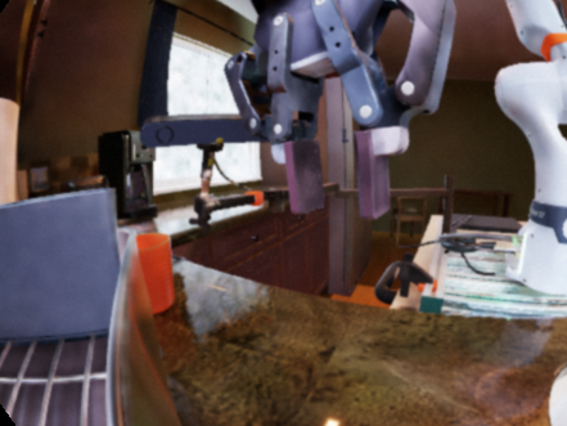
Prompt: what is distance of the spot at [367, 342] to the camera
(Unit: mm)
Response: It's about 198 mm away.

Prompt: Which of the spot at [287, 156] or the spot at [152, 88] is the shorter distance from the camera?
Response: The spot at [287, 156] is closest.

Prompt: Which one is farther, camera-wise: the coffee maker at [142, 182] or the spot at [318, 3]?
Response: The coffee maker at [142, 182] is more distant.

